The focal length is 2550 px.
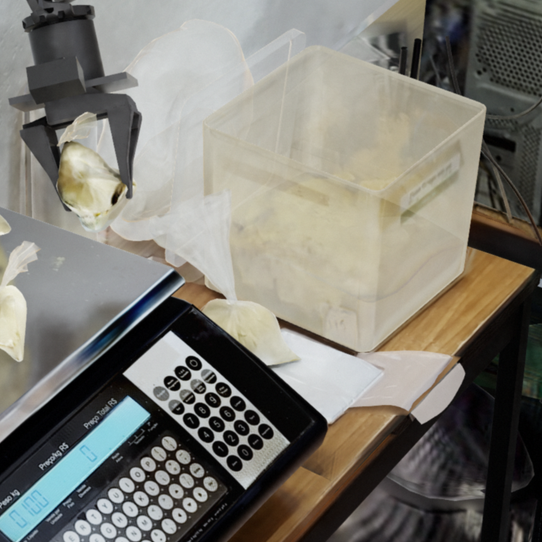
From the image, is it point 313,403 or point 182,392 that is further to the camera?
point 313,403

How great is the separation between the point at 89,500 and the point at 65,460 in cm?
3.9

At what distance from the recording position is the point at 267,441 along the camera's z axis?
2163 mm

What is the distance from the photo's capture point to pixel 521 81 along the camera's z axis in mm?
2662

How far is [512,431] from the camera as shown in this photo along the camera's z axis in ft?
8.77

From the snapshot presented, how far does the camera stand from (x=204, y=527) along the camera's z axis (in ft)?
6.83

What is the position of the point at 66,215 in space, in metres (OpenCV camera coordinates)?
(-0.199, -0.054, 2.487)

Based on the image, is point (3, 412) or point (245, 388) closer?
point (3, 412)

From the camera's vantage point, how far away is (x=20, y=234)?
2251 mm

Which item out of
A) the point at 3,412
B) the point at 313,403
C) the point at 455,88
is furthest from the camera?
the point at 455,88

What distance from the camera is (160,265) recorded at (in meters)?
2.21

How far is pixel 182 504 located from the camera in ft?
6.83

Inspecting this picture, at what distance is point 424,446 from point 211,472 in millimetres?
794

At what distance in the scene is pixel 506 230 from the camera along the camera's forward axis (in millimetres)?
2760

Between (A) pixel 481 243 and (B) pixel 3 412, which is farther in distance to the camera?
(A) pixel 481 243

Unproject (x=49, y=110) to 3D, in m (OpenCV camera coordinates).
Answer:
(-0.186, -0.135, 2.140)

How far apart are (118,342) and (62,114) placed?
199 mm

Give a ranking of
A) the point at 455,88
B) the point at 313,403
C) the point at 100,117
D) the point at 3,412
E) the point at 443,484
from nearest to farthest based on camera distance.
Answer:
the point at 3,412 → the point at 100,117 → the point at 313,403 → the point at 455,88 → the point at 443,484

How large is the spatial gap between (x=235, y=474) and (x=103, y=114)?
0.33m

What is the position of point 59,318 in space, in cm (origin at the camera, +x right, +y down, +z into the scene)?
(-17.7, 4.0, 214.4)

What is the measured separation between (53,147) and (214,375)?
0.24 metres

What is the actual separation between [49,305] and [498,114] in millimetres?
716

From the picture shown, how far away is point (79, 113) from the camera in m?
2.14
